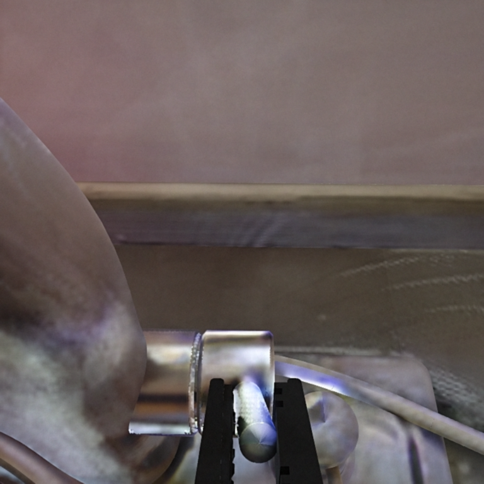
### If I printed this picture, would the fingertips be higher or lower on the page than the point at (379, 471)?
Higher.

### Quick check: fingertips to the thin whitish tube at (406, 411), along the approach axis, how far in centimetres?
6.3 centimeters.

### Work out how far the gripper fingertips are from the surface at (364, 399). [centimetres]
12.3 centimeters.

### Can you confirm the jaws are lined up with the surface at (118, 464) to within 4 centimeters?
No.

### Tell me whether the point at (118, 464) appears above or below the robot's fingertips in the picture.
Below.

